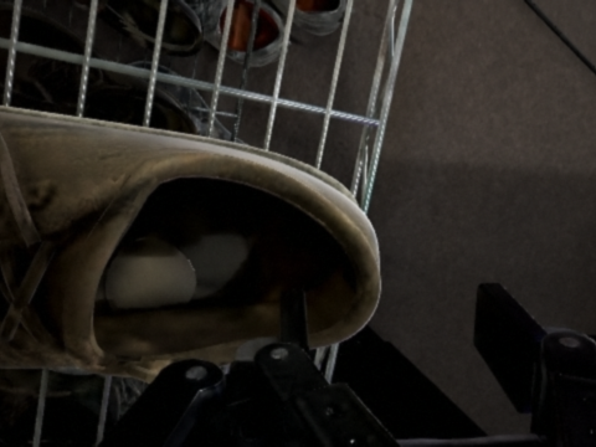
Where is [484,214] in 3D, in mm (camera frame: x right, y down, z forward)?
(366, -18, 1011)

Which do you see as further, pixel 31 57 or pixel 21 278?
pixel 31 57

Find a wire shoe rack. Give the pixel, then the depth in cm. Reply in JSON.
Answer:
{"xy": [68, 57], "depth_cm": 24.1}

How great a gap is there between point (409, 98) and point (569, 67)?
352 mm

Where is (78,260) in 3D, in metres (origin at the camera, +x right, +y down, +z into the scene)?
(-0.066, 0.011, 0.159)

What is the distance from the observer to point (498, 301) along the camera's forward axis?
5.82 inches

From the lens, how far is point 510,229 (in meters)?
1.036

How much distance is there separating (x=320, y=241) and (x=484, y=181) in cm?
82.8

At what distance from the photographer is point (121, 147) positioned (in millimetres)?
185

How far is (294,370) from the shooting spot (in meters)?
0.112

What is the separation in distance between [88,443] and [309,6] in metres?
0.680

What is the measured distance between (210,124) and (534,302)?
1.015 meters

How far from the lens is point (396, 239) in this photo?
3.167 feet

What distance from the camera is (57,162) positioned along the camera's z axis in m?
0.174

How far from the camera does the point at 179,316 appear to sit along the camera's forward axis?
230 mm

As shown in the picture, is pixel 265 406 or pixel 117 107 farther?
pixel 117 107

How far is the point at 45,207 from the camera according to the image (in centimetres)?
16.7

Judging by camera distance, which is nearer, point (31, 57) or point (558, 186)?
point (31, 57)
